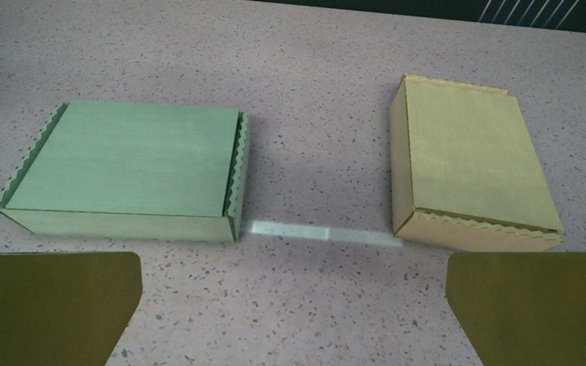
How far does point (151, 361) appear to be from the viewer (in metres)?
0.189

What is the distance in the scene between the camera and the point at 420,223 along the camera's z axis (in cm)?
21.5

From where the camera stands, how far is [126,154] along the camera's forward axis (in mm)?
224

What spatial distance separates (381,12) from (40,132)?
431 millimetres

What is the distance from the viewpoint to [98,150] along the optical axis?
225mm

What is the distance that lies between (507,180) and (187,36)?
37.6cm

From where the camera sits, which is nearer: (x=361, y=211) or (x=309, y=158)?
(x=361, y=211)

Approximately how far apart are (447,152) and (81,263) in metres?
0.247

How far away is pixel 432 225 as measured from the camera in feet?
0.703

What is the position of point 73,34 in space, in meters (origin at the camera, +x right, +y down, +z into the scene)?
(-0.266, -0.180, 0.371)

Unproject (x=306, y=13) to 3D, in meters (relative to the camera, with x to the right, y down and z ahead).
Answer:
(0.019, -0.237, 0.427)

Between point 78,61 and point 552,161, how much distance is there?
50.7 cm

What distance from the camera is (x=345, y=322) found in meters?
0.207

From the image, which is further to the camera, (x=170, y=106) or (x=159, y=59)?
(x=159, y=59)

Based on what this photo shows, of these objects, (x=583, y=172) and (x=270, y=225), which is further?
(x=583, y=172)

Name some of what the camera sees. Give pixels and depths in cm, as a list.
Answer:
- yellow cardboard box (492, 191): 22.4 cm
- green cardboard box (126, 170): 21.7 cm

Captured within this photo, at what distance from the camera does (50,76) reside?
327 millimetres

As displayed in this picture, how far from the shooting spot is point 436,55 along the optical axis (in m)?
0.387
